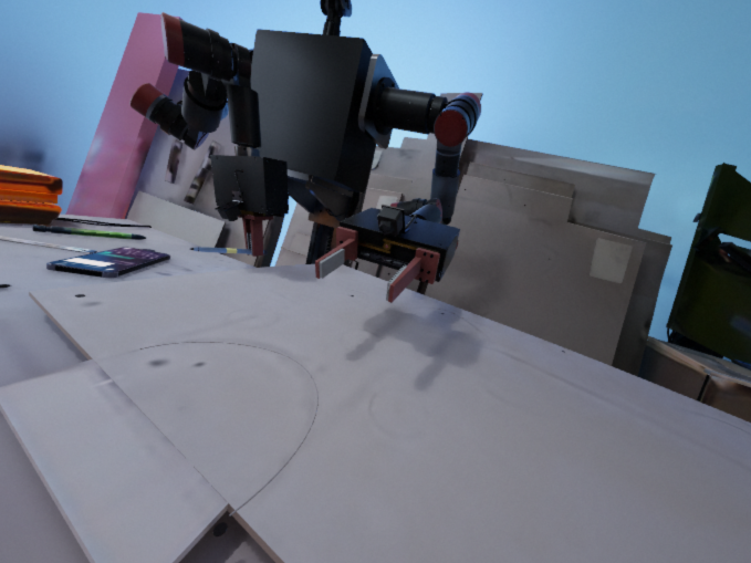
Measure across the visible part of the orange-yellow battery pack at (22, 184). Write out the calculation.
True size ≈ 6.3 cm
Edge pixels: (21, 201), (23, 169)
Apparent size = √((23 - 21)² + (201 - 169)²) = 32 px
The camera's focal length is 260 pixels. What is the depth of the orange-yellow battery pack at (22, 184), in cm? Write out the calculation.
Depth = focal length · true size / apparent size = 260 · 6.3 / 32 = 51.2 cm
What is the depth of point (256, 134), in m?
0.428
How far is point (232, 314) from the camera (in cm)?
31.9
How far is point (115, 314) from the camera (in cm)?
26.6
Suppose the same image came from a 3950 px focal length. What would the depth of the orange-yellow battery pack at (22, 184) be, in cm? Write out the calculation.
Depth = focal length · true size / apparent size = 3950 · 6.3 / 32 = 777.7 cm
